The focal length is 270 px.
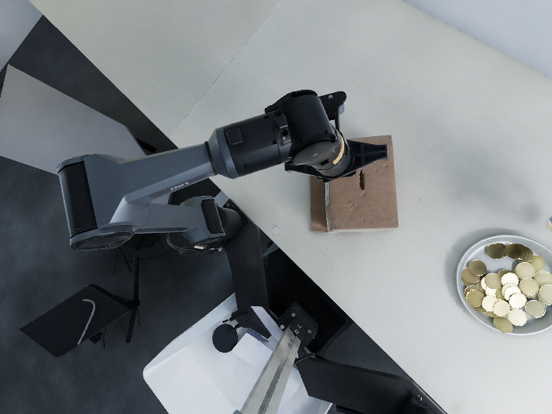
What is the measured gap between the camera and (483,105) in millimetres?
619

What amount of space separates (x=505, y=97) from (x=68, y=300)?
1.733 metres

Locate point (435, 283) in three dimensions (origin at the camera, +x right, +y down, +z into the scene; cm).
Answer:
(35.7, 17.0, 59.9)

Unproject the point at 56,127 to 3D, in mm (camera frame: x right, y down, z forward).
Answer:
(-1133, -412, 1385)

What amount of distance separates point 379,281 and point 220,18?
0.874 metres

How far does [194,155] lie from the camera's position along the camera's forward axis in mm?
279

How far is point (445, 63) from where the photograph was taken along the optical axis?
649 millimetres

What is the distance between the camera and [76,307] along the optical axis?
3.981ft

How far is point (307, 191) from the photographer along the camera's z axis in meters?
0.692

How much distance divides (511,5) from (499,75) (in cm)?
13.8

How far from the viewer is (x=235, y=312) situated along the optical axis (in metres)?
0.686

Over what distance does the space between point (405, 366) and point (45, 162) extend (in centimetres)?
176.3

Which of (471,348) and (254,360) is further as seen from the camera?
(254,360)

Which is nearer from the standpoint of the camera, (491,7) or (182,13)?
(491,7)

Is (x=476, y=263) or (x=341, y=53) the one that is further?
(x=341, y=53)

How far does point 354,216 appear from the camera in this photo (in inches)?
21.84

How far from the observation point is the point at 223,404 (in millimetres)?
695
